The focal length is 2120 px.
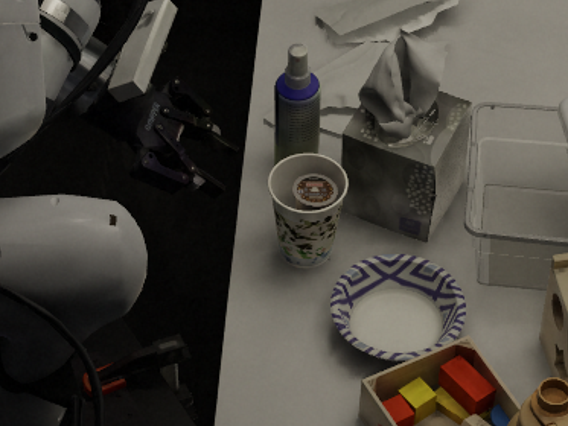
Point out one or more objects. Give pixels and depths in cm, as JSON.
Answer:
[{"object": "patterned paper bowl", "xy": [395, 317], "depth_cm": 235.0}, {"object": "paper cup", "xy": [306, 239], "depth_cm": 234.5}]

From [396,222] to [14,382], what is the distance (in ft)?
2.52

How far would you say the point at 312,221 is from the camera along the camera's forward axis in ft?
7.60

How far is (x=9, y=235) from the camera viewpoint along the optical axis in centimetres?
166.7

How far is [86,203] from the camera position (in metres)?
1.70

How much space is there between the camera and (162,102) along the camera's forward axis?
2.30 metres

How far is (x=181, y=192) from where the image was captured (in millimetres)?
3391

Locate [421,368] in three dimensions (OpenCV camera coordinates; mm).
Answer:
(146, 166, 2251)

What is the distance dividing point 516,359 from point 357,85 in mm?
428

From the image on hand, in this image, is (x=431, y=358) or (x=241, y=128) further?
(x=241, y=128)

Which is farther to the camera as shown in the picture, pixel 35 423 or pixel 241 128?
pixel 241 128

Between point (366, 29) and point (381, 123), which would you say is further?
point (366, 29)

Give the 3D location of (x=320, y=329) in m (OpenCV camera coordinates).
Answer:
(0.040, 0.129, 2.339)

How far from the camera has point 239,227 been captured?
243.2 cm

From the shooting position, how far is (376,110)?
235.8 centimetres

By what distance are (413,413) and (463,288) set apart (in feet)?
0.68

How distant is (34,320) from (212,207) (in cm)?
169.1

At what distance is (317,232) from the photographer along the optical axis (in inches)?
91.98
